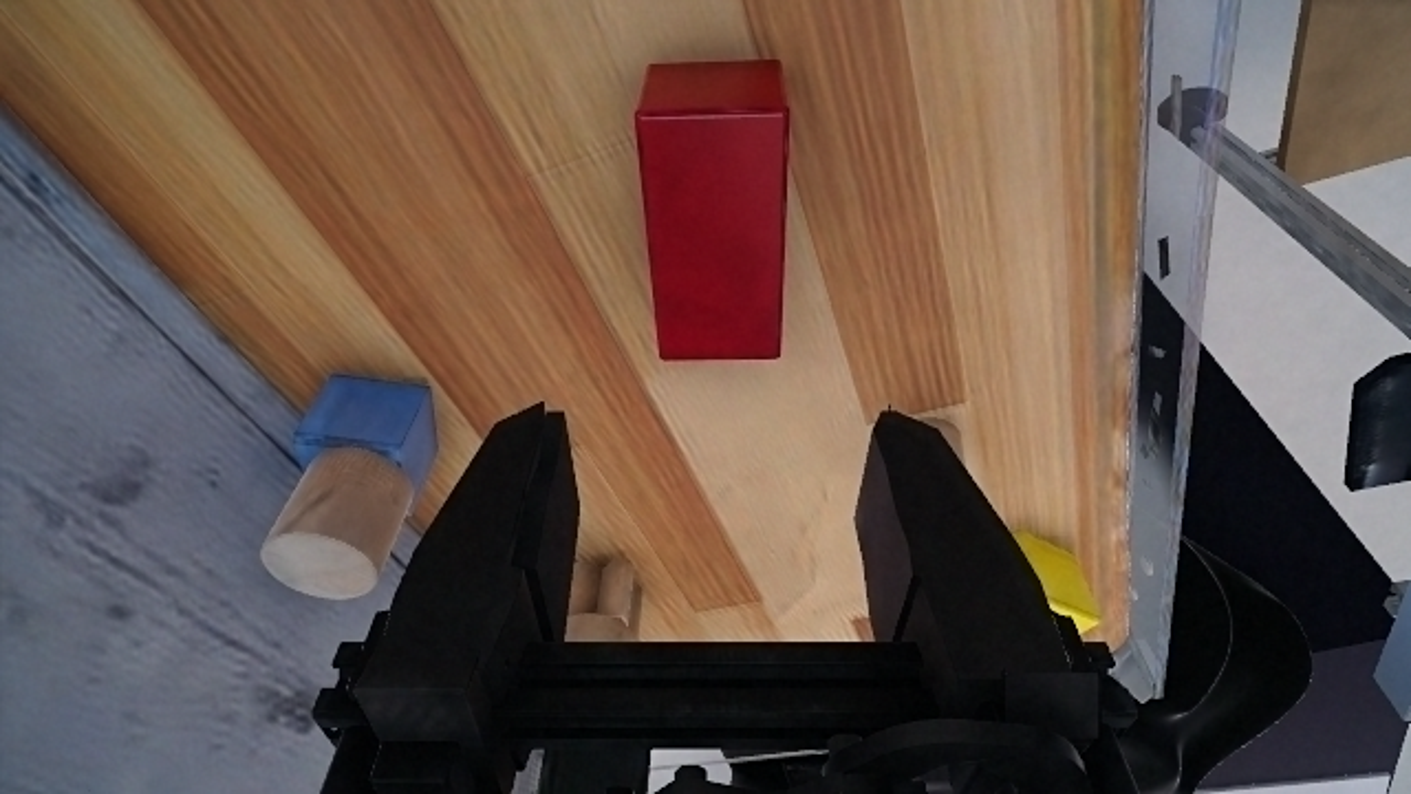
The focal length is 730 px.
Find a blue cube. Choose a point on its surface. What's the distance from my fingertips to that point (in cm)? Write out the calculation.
Where the fingertips would meet: pixel (717, 457), depth ≈ 12.7 cm
Blue cube: pixel (411, 424), depth ≈ 20.9 cm
Ahead = object depth - fingertip depth = 20.9 - 12.7 = 8.2 cm
Right of the fingertips ≈ -8.7 cm
Down from the fingertips ≈ -0.3 cm
Straight-line distance = sqrt(ahead^2 + right^2 + down^2) = sqrt(8.2^2 + (-8.7)^2 + (-0.3)^2) = 12.0 cm
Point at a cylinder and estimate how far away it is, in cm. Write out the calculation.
Location: (336, 499)
Opposite edges: (304, 592), (375, 452)
Apparent size = sqrt((375 - 304)^2 + (592 - 452)^2) = 157 px
Physical size ≈ 4.0 cm
Depth = focal length * physical size / apparent size = 730 * 4.0 / 157 = 18.6 cm
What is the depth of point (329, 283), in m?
0.199
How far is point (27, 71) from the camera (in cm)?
16.4
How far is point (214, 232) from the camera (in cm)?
19.0
